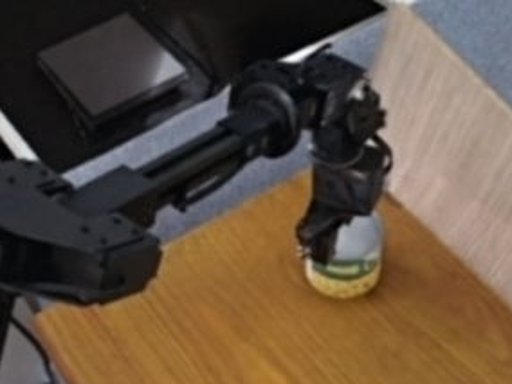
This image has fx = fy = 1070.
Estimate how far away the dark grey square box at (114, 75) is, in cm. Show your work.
Real size ≈ 11.7 cm
Edge pixels: (67, 97), (167, 51)
Size in pixels = sqrt((167 - 67)^2 + (97 - 51)^2) = 110 px
Distance = focal length * real size / size in pixels = 1070 * 11.7 / 110 = 113.8 cm
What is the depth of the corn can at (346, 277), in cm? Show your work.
Real size ≈ 6.0 cm
Edge pixels: (308, 280), (378, 275)
Size in pixels = sqrt((378 - 308)^2 + (280 - 275)^2) = 70 px
Distance = focal length * real size / size in pixels = 1070 * 6.0 / 70 = 91.7 cm
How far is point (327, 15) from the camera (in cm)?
116.4
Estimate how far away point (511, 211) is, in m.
0.85
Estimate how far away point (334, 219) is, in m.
0.80
